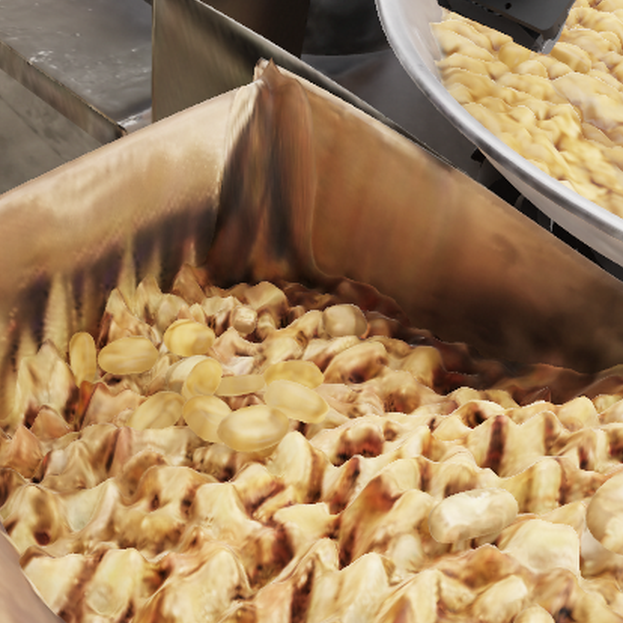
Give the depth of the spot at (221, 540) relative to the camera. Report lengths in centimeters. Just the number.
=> 33.0
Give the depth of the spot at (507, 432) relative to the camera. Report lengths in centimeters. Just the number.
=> 32.1
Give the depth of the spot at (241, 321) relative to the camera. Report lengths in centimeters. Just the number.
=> 47.1
